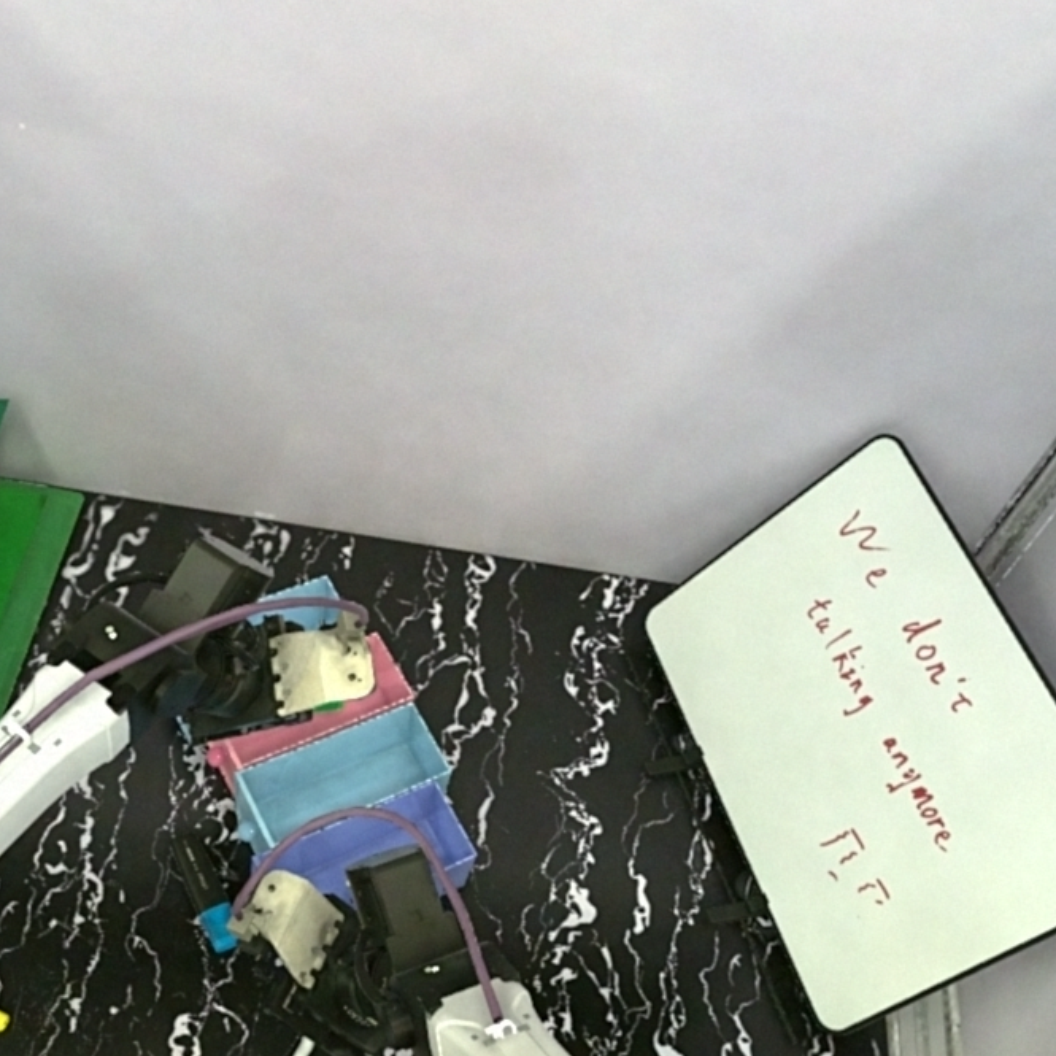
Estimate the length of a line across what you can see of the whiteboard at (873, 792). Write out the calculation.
Real size ≈ 41.6 cm
Edge pixels: (724, 549), (982, 970)
Size in the image = √((982 - 724)² + (970 - 549)²) = 494 px
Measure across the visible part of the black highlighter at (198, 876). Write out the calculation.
Real size ≈ 7.2 cm
Edge pixels: (180, 835), (213, 908)
Size in the image = √((213 - 180)² + (908 - 835)²) = 80 px
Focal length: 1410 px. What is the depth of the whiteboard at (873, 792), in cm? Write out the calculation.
Distance from the camera = focal length × real size / size in the image = 1410 × 41.6 / 494 = 118.7 cm
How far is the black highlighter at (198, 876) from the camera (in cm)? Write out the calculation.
Distance from the camera = focal length × real size / size in the image = 1410 × 7.2 / 80 = 126.9 cm
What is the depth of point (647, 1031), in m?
1.150
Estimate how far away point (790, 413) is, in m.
1.206
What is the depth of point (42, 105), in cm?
104.5
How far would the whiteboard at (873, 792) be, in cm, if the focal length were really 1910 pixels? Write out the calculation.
Distance from the camera = focal length × real size / size in the image = 1910 × 41.6 / 494 = 160.8 cm
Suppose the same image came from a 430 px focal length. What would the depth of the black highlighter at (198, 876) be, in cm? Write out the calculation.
Distance from the camera = focal length × real size / size in the image = 430 × 7.2 / 80 = 38.7 cm
